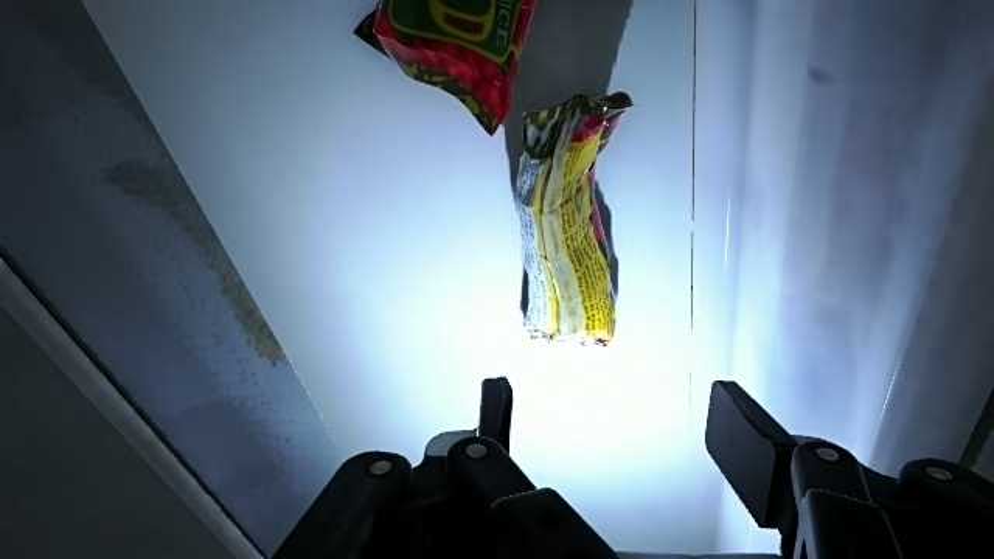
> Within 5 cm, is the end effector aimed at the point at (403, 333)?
no
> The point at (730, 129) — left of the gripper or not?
no
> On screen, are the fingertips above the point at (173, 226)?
no
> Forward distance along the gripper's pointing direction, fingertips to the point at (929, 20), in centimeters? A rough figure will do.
1 cm
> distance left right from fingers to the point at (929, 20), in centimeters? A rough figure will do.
right by 9 cm
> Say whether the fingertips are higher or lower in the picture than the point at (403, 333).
lower
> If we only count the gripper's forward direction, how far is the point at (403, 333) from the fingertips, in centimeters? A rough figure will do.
21 cm
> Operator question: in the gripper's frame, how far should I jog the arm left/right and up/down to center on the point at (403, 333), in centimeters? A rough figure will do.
left by 9 cm and down by 5 cm
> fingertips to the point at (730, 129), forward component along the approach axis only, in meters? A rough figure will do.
0.13 m
